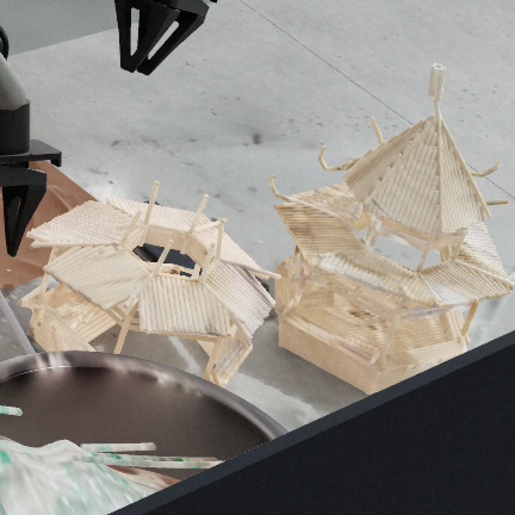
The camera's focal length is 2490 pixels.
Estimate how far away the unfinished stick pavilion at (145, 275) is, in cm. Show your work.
True span: about 20.7 cm
Edges: (50, 255), (275, 302)
Span in the image = sqrt((275 - 50)^2 + (302 - 255)^2) = 230 px
Distance from the camera = focal length * true span / span in the image = 2490 * 20.7 / 230 = 224.1 cm
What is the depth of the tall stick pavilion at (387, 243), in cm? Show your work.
True span: about 22.0 cm
Edges: (275, 309), (479, 190)
Span in the image = sqrt((479 - 275)^2 + (309 - 190)^2) = 236 px
Distance from the camera = focal length * true span / span in the image = 2490 * 22.0 / 236 = 232.1 cm
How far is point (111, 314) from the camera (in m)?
2.176
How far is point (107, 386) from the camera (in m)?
2.081
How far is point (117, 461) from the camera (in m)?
1.996
